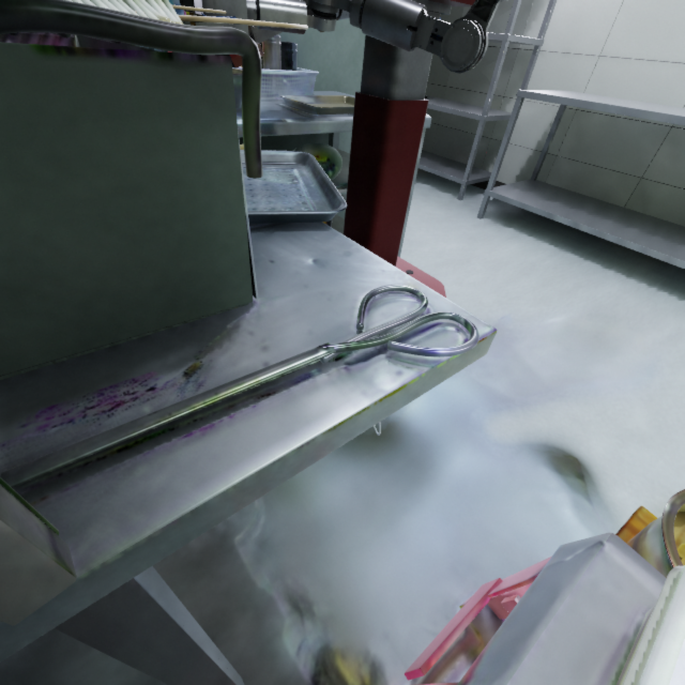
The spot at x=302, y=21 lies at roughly 603 mm from the camera.
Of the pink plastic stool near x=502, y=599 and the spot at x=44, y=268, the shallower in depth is the spot at x=44, y=268.
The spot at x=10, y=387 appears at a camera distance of 228 mm.
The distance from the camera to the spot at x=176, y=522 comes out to 176 mm.
